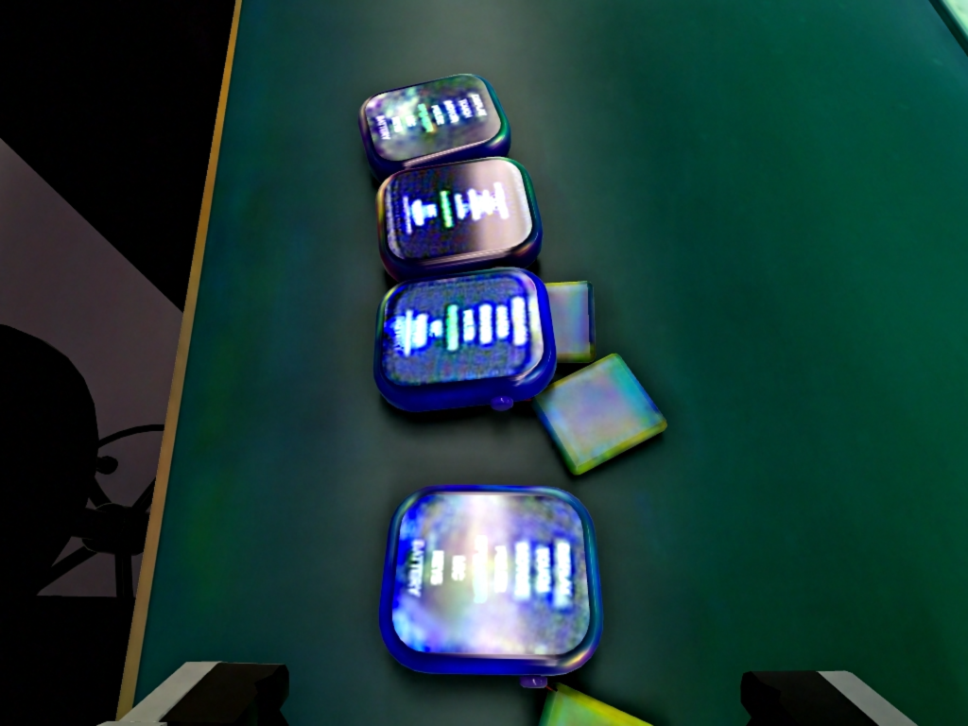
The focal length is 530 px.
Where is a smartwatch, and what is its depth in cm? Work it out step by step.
Position in the image: (427, 221)
Edge pixels: (377, 227), (538, 209)
Size in pixels = √((538 - 377)² + (227 - 209)²) = 162 px
Real size ≈ 5.0 cm
Depth = focal length · real size / size in pixels = 530 · 5.0 / 162 = 16.4 cm
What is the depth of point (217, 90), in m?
0.436
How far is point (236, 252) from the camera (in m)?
0.177
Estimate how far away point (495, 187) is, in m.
0.166
